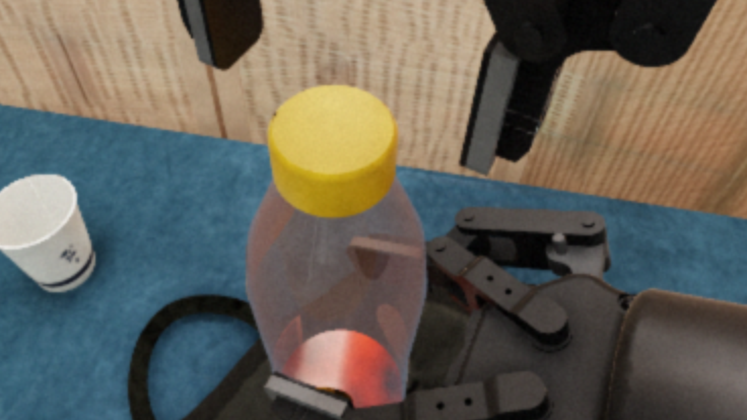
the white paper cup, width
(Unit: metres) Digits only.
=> 0.102
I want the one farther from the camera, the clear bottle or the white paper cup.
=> white paper cup
